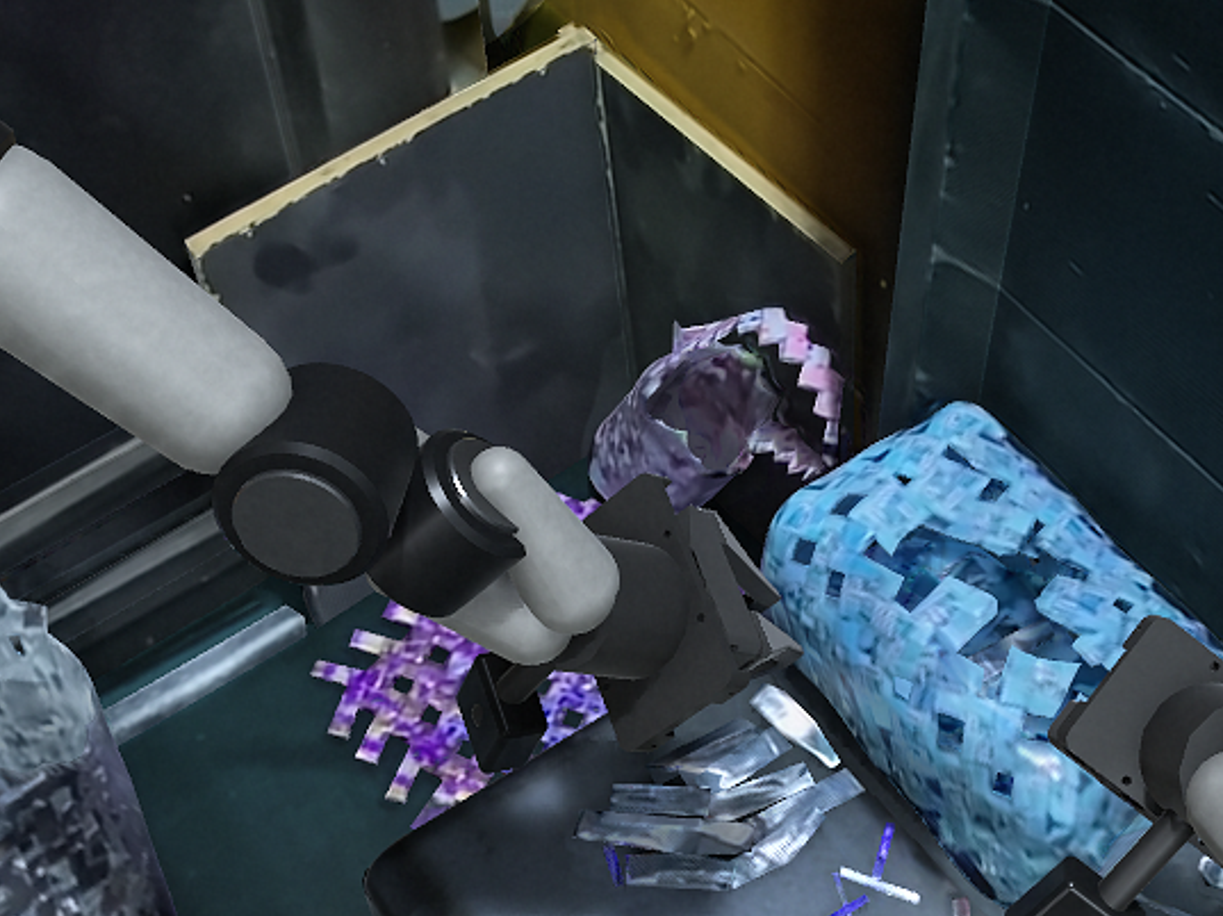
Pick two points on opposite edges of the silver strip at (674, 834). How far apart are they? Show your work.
Physical span ≈ 8.8 cm
Edges: (574, 827), (751, 841)
Span in the image = √((751 − 574)² + (841 − 827)²) = 178 px
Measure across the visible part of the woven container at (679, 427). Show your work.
Physical span ≈ 9.9 cm
Edges: (701, 326), (725, 484)
Span in the image = √((725 − 701)² + (484 − 326)²) = 160 px
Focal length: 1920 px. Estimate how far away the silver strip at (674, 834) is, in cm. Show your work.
Depth = focal length × physical span ÷ span in the image = 1920 × 8.8 ÷ 178 = 94.9 cm
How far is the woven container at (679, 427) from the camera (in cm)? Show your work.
Depth = focal length × physical span ÷ span in the image = 1920 × 9.9 ÷ 160 = 118.8 cm
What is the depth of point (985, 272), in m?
0.916
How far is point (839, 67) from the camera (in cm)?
95.8
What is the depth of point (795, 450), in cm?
113.9
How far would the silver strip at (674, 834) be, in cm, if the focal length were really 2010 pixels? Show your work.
Depth = focal length × physical span ÷ span in the image = 2010 × 8.8 ÷ 178 = 99.4 cm
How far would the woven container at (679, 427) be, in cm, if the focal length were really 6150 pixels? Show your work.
Depth = focal length × physical span ÷ span in the image = 6150 × 9.9 ÷ 160 = 380.5 cm
